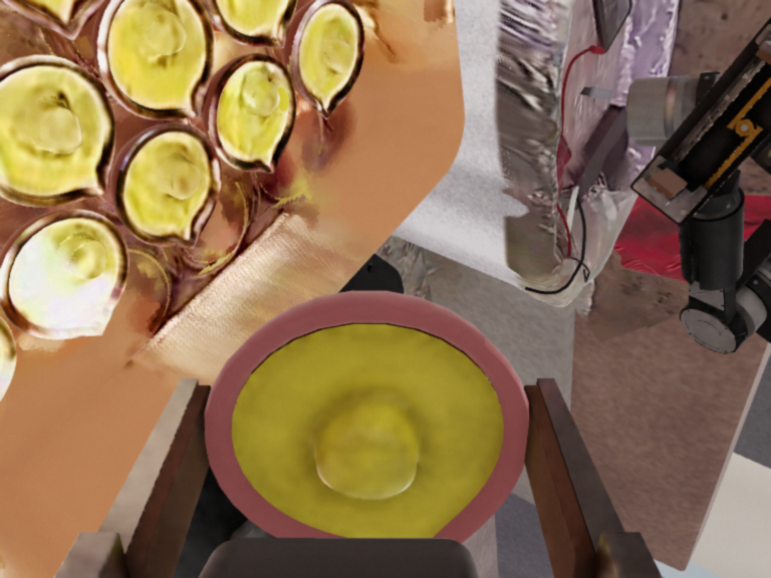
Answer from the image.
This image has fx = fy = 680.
Quick one: is the small oval cup @ <81, 278> leftward of the tool tip?
1) No
2) Yes
2
Quick one: depth of the small oval cup @ <81, 278>?
1) 254 mm
2) 129 mm
3) 357 mm
4) 181 mm
3
